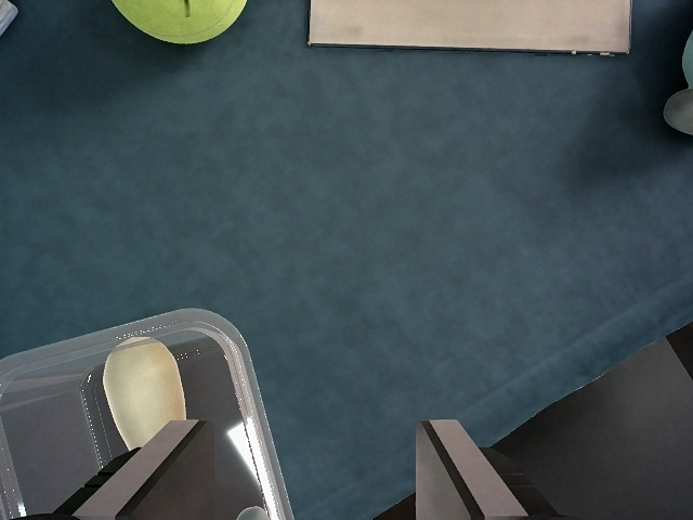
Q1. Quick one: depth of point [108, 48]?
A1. 26.2 cm

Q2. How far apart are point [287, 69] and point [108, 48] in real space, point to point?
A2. 9.1 cm

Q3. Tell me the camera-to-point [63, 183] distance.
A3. 26.2 cm

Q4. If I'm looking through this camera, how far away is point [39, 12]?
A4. 26.2 cm

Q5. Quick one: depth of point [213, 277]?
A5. 26.1 cm

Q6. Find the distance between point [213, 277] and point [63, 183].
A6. 9.0 cm

